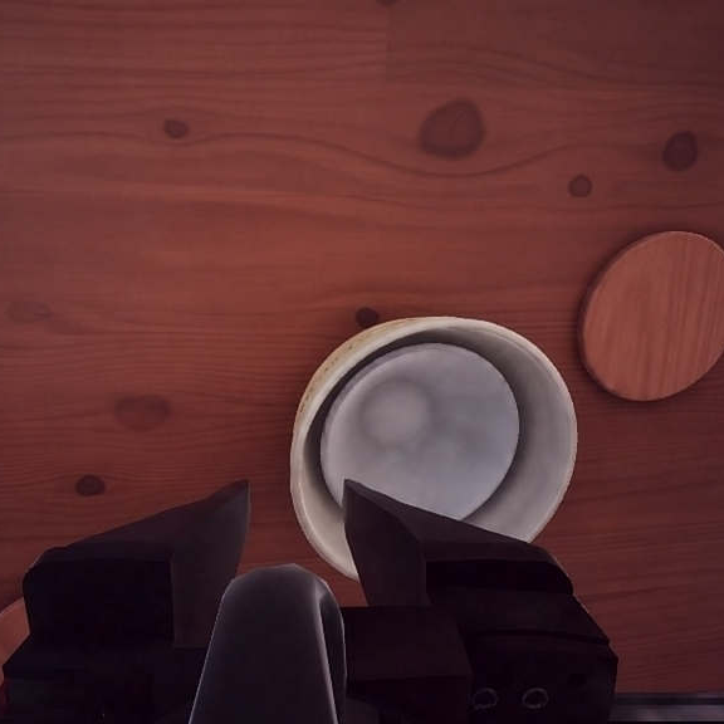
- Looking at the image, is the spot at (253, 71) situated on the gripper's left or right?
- Left!
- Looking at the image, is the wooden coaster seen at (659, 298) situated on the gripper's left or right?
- Right!
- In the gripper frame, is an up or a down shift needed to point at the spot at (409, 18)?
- Go up.
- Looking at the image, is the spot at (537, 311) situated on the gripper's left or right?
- Right!
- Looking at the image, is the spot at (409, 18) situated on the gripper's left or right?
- Right!
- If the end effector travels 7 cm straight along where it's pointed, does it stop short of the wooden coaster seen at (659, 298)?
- yes
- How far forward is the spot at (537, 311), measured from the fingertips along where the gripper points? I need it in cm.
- It's 9.5 cm.
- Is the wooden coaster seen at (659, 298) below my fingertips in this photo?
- No.
